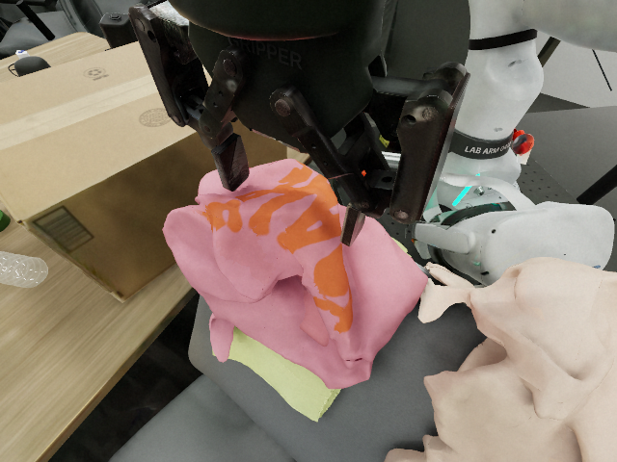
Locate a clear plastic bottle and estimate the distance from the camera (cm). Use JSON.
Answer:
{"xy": [11, 264], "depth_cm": 53.2}

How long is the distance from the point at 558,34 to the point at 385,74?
385 mm

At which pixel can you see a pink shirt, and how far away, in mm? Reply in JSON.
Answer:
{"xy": [248, 261], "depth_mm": 180}

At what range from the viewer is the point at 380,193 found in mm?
133

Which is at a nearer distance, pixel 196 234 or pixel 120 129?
pixel 196 234

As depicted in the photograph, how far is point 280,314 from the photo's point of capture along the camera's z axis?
245mm

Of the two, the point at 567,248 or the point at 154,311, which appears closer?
the point at 567,248

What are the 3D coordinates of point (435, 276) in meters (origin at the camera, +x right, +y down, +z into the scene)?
(0.100, 0.036, 0.227)

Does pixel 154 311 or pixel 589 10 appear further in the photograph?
pixel 154 311

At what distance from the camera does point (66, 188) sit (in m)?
0.382

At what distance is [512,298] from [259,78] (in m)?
0.184

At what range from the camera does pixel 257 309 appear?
0.821 feet

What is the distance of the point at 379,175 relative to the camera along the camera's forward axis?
0.452 ft

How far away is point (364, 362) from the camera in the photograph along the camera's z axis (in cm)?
21.8

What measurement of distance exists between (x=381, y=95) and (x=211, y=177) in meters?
0.184

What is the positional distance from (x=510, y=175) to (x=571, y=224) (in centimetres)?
26.0

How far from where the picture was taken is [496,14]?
0.367 metres

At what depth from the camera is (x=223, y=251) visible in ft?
0.564

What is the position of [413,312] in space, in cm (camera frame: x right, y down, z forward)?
(8.4, 6.5, 23.1)
